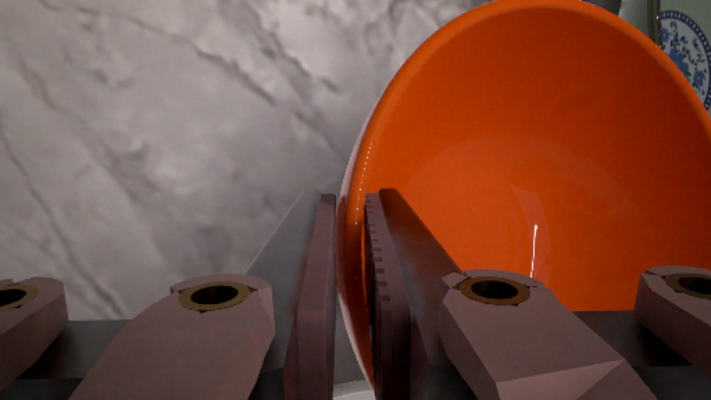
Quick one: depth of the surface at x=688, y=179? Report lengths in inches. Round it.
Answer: About 6 in.
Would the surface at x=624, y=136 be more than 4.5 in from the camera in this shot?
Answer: Yes.
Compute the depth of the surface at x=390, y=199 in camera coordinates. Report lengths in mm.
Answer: About 98 mm.
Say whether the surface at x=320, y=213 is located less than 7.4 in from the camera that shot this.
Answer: Yes.
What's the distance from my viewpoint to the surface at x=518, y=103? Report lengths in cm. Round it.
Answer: About 15 cm.
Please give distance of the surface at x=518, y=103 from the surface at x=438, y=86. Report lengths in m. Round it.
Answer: About 0.03 m.
